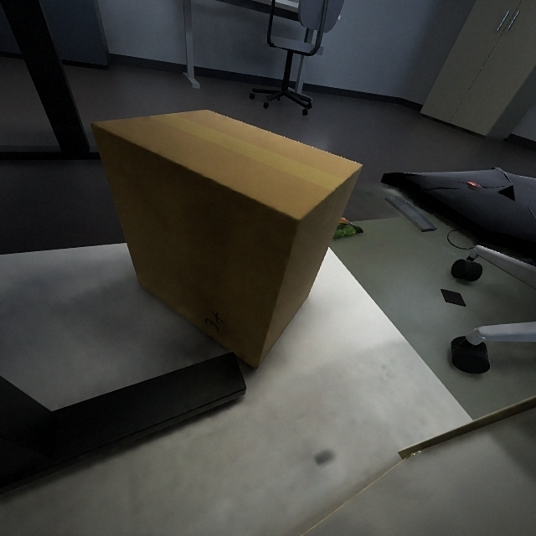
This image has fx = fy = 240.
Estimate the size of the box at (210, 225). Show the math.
Physical size ≈ 37.9 cm
Opposite edges: (108, 182), (318, 271)
Size in the image = √((318 - 108)² + (271 - 182)²) = 228 px
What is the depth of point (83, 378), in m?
0.398
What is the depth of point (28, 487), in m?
0.302
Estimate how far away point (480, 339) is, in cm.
47.4
